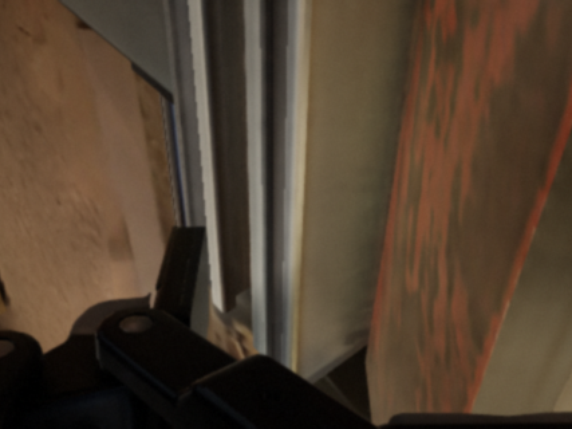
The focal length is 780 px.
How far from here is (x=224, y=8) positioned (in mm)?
229

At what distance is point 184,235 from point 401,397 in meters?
0.110

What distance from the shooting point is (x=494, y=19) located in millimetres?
136

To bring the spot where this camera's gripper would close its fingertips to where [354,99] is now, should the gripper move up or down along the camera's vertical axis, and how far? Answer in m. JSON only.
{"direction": "up", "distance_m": 0.037}

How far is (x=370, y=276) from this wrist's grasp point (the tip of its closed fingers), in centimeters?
10.3

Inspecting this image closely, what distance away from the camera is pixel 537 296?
0.128 metres

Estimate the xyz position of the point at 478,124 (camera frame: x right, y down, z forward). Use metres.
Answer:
(0.037, -0.017, 0.147)

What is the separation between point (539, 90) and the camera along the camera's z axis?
11.4 centimetres

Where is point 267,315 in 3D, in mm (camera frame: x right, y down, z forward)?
(-7, 37, 282)

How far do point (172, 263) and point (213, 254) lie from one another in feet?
0.517

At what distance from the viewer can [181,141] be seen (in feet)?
0.944

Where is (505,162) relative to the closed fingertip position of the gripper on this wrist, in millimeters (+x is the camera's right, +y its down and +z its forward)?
(10, -15, -41)

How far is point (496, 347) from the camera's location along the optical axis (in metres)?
0.138

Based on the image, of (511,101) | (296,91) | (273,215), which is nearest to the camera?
(511,101)

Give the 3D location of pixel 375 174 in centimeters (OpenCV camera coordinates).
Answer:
(2.7, -1.2, 23.5)

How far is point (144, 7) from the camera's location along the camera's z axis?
40.5 centimetres

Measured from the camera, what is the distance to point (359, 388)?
411 millimetres

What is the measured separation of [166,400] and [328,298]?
166mm

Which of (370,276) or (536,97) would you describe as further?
(370,276)

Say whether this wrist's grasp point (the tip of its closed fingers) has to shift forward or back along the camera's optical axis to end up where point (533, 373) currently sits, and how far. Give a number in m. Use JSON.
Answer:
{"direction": "back", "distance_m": 0.027}

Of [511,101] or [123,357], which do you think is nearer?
[123,357]

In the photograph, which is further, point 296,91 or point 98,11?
point 98,11

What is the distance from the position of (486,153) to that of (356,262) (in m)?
0.122

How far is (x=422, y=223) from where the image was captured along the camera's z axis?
0.199 meters

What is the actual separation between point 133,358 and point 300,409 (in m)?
0.028

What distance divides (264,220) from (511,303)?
0.127m

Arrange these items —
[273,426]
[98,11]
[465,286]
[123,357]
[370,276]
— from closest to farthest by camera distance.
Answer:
[273,426] < [123,357] < [465,286] < [370,276] < [98,11]
